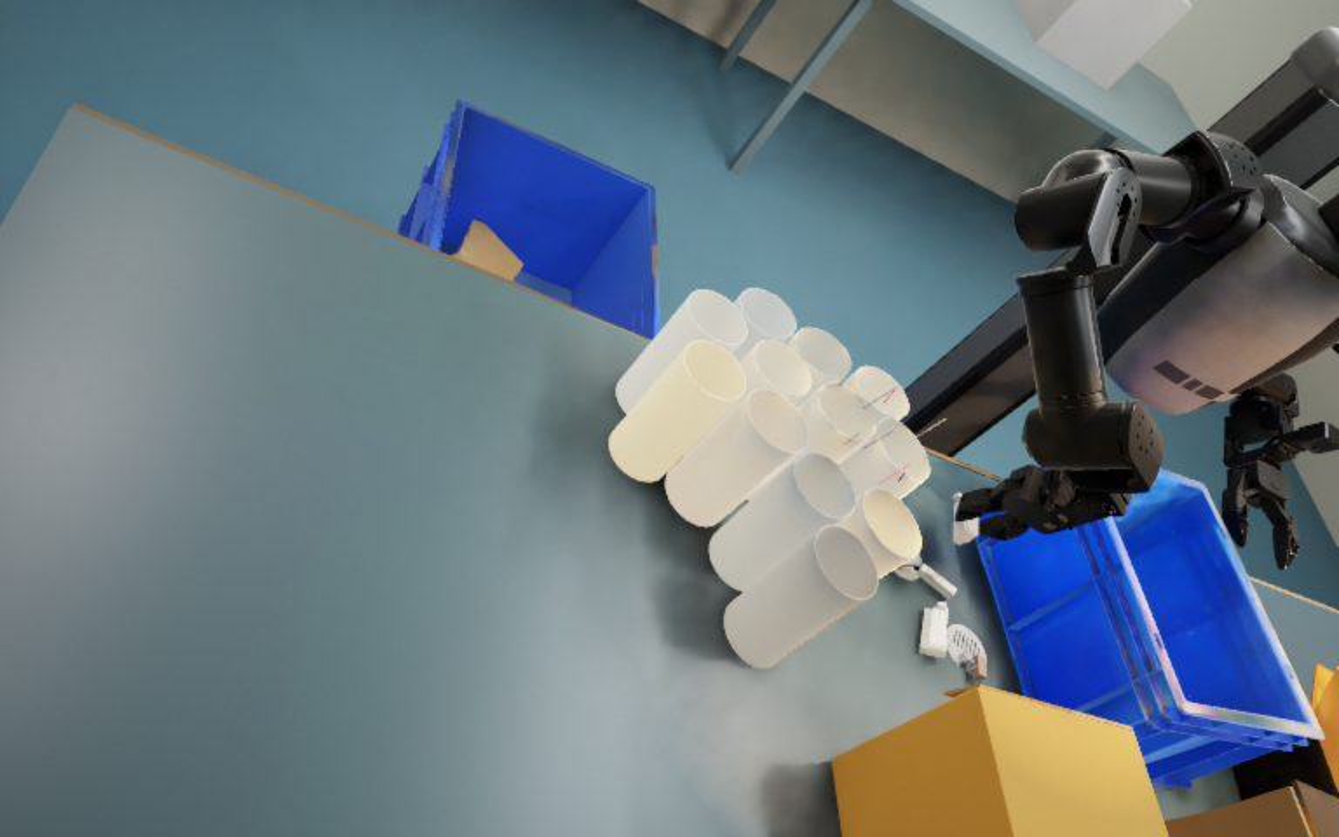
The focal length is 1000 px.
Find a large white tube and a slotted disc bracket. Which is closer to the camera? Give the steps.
Large white tube: pixel (759, 438), depth ≈ 112.3 cm
Slotted disc bracket: pixel (978, 665), depth ≈ 133.8 cm
Depths: 112.3 < 133.8
Closer: large white tube
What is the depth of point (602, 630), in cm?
108.4
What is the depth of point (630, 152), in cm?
309.5
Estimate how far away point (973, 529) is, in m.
1.412
